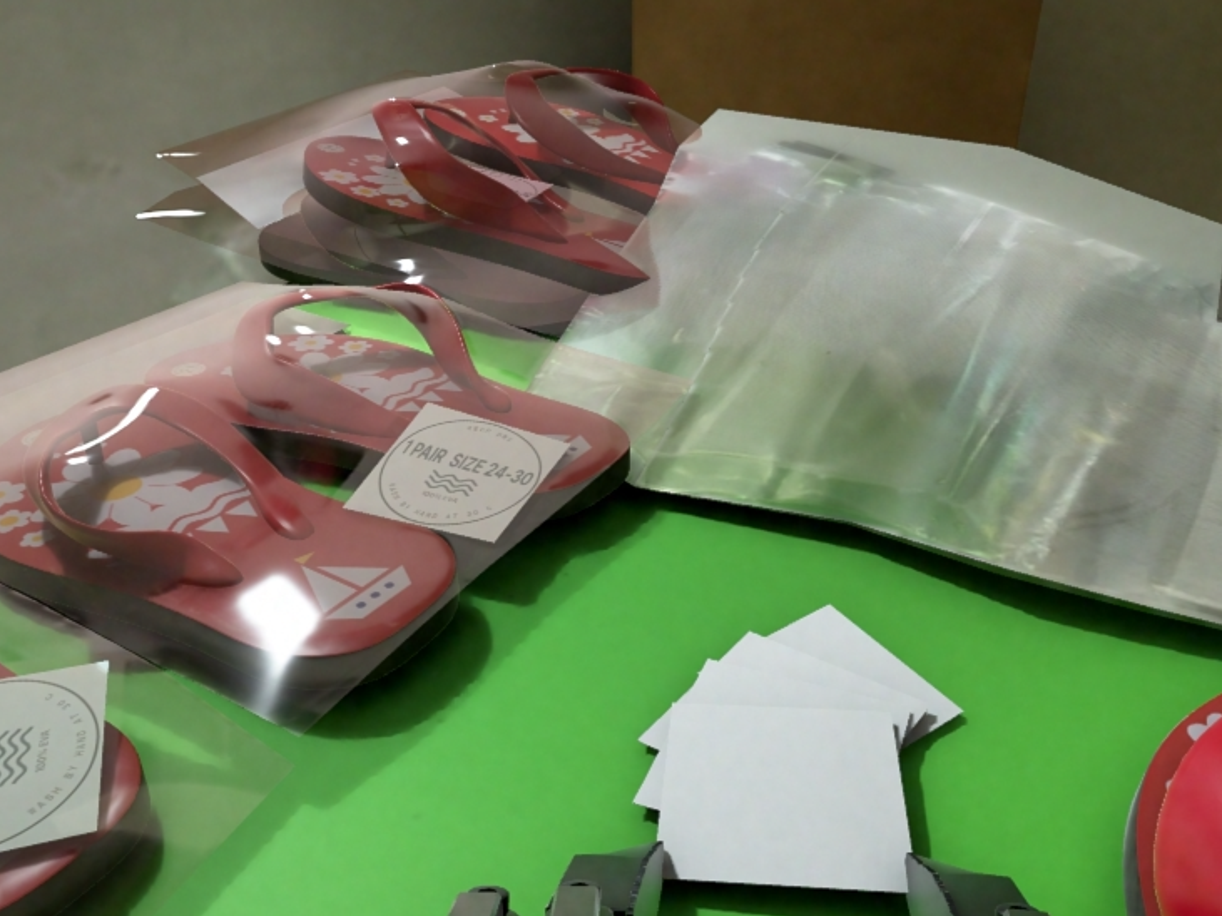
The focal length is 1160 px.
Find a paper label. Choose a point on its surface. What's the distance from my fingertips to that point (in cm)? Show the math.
Where the fingertips would meet: at (783, 864), depth ≈ 23.0 cm
Paper label: at (748, 796), depth ≈ 24.3 cm
Ahead = object depth − fingertip depth = 24.3 − 23.0 = 1.3 cm
Right of the fingertips ≈ -0.6 cm
Down from the fingertips ≈ -1.0 cm
Total distance = √(ahead² + right² + down²) = √(1.3² + (-0.6)² + (-1.0)²) = 1.7 cm
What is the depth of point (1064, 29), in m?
1.516
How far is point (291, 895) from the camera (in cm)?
22.7
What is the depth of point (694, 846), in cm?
23.2
